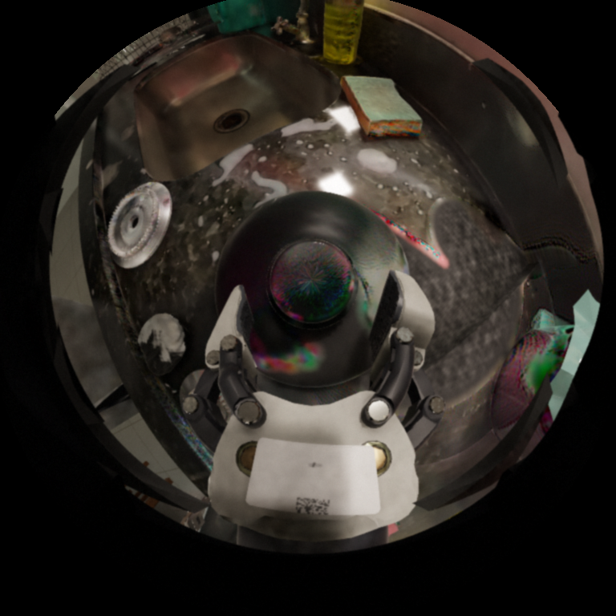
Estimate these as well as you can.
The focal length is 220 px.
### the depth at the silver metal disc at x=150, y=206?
19 cm.

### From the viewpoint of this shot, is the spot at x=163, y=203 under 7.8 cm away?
No.

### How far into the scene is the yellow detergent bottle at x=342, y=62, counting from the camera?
18 cm.

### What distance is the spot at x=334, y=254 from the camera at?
14 cm.

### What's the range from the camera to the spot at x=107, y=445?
1 cm.

